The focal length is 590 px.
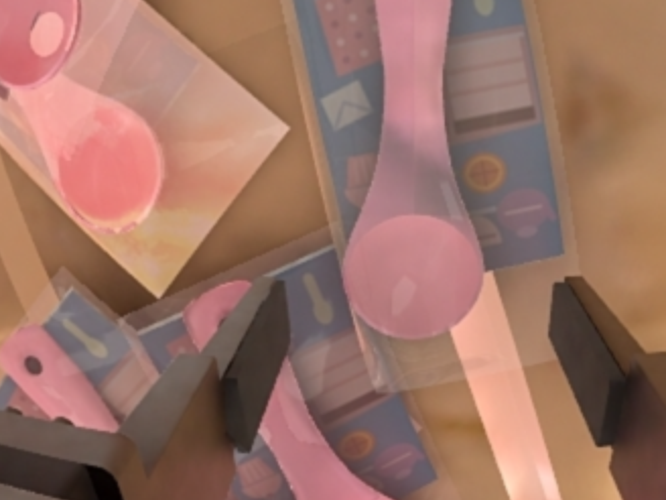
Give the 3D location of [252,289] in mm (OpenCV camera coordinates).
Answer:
(-17, 9, 127)

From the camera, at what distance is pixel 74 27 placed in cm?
13.6

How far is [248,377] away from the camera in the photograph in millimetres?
100

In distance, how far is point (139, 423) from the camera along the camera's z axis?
0.244ft

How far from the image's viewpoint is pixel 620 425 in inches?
3.42

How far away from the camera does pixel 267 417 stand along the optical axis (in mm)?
162

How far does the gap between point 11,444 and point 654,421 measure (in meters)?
0.08

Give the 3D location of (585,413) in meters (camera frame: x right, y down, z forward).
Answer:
(0.045, 0.031, 0.098)

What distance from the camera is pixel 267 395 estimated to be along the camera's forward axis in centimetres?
11.3

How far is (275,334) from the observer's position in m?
0.12

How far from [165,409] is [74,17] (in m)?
0.11

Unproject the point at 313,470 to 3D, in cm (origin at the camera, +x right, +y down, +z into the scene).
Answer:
(-0.7, 6.5, 16.6)

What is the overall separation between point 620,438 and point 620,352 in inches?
0.60

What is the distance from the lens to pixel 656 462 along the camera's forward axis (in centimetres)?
7.1

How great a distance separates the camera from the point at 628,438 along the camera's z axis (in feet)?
0.27
